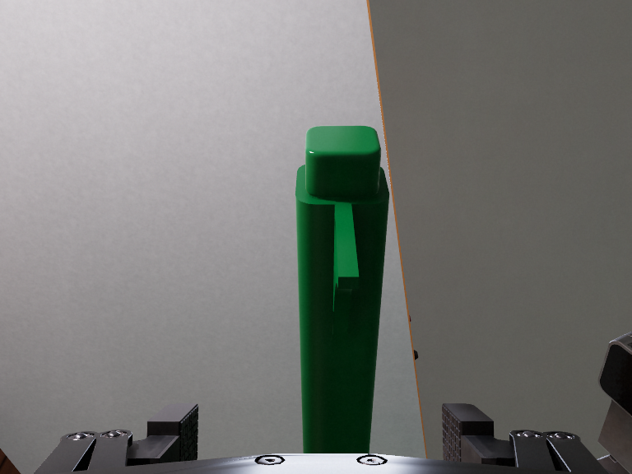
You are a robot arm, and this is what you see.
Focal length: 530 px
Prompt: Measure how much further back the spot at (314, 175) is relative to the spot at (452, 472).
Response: Roughly 4.7 cm.

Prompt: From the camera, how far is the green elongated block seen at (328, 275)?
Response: Somewhere near 13.8 cm.

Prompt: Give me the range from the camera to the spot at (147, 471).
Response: 7.8 cm or so.

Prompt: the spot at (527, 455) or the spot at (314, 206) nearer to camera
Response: The spot at (527, 455) sits closer.

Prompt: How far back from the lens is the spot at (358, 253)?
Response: Somewhere near 13.4 cm.

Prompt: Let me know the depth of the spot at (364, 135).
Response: Approximately 13.1 cm.

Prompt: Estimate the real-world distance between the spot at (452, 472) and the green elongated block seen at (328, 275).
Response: It's about 6.7 cm.

